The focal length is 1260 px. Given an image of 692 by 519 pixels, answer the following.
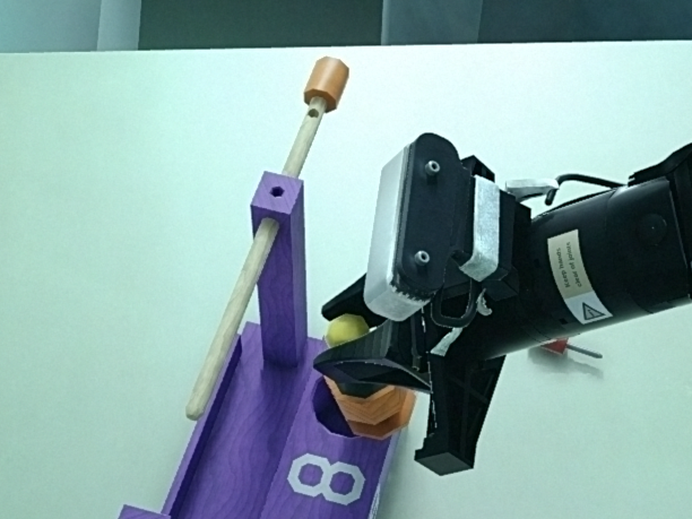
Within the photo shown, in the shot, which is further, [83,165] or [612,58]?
[612,58]

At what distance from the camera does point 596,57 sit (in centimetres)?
95.8

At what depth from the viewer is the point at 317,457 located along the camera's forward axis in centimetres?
71.3

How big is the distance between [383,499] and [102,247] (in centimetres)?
25.7

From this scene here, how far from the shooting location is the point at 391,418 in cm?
69.9

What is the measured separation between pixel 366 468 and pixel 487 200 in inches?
8.70

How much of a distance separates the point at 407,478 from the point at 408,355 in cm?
19.8

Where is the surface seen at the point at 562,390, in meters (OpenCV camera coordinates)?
(0.137, 0.083, 0.798)

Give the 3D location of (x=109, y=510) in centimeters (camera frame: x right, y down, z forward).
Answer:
(-13.7, 14.5, 75.3)

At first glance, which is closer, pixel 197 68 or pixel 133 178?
pixel 133 178

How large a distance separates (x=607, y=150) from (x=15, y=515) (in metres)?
0.468

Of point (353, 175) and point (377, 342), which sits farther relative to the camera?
point (353, 175)

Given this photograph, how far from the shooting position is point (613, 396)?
79.6 centimetres

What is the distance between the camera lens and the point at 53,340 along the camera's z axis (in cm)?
81.5

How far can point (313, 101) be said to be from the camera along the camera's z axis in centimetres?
71.3

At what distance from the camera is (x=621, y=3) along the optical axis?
1.579 m

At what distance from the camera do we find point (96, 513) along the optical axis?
0.752 m
